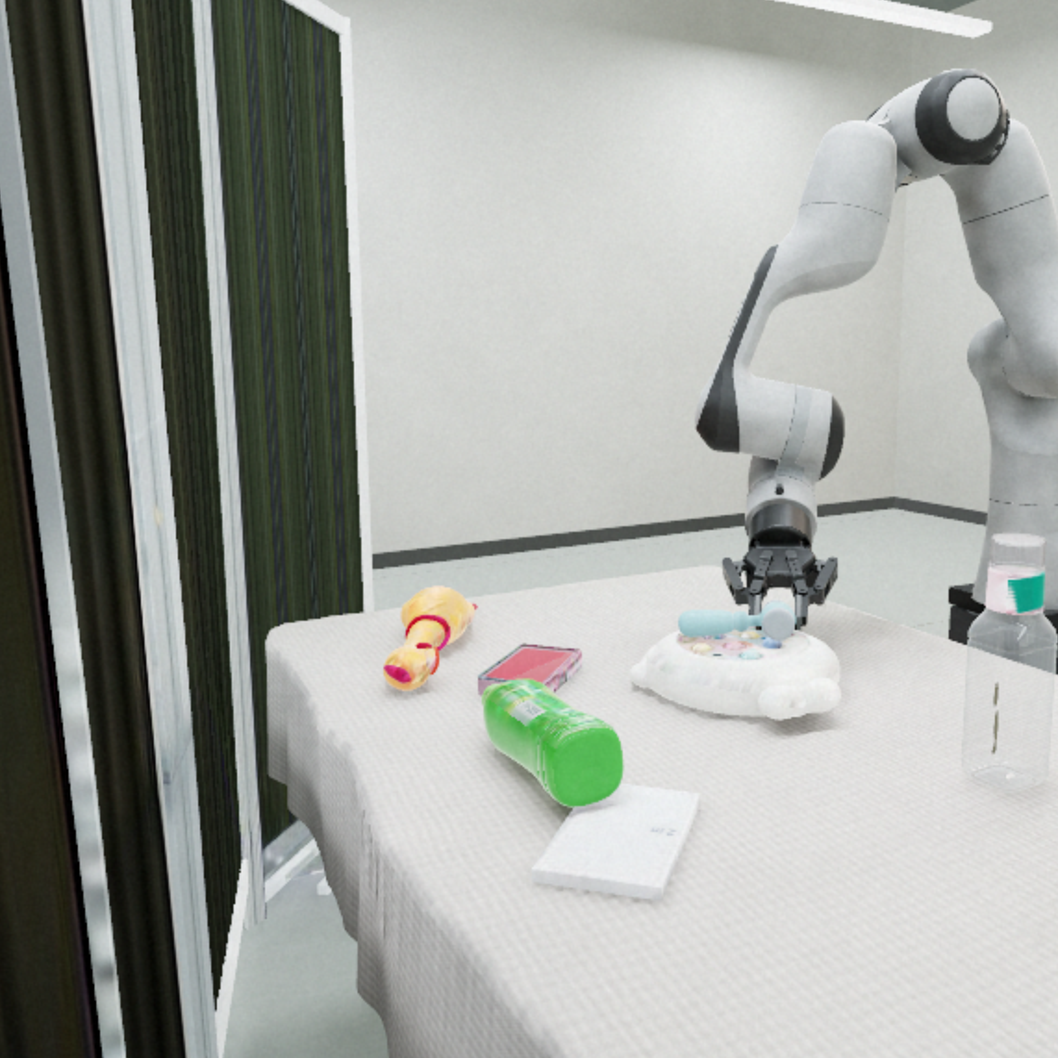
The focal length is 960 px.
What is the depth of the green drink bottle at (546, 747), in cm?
82.1
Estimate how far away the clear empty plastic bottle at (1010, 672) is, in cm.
79.3
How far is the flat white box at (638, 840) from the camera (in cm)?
72.2
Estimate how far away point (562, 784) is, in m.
0.741
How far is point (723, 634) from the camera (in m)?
1.069
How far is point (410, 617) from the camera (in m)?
1.184
